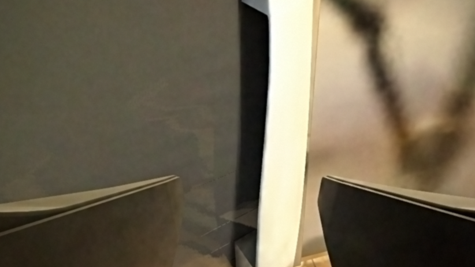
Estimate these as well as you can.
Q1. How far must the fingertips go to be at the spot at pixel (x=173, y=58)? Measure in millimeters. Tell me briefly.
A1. 50 millimeters from the fingertips.

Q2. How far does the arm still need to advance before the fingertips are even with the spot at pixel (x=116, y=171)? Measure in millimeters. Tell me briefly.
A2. Roughly 19 millimeters.

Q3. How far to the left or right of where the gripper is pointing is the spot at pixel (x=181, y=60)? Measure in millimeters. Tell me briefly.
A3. From here, 23 millimeters to the left.

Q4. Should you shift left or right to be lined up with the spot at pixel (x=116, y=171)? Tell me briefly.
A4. Left, no doubt.

